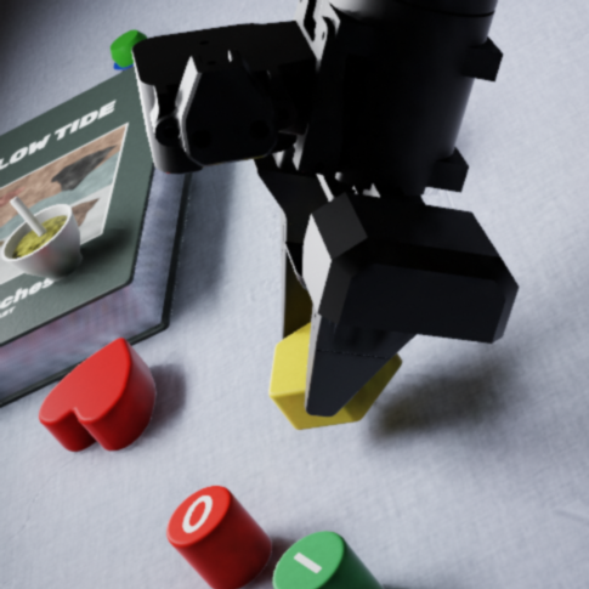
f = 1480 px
Input: Could you estimate how far the red cylinder seen at column 209, row 524 is from the camera in centimetres?
Output: 53.1 cm.
Input: How wide should I open the fingers to get around the red heart seen at column 74, row 406 in centimetres?
Output: 5.3 cm.
Input: I'm about to grab the red cylinder seen at column 209, row 524. How wide is it in centimetres?
Output: 3.9 cm.
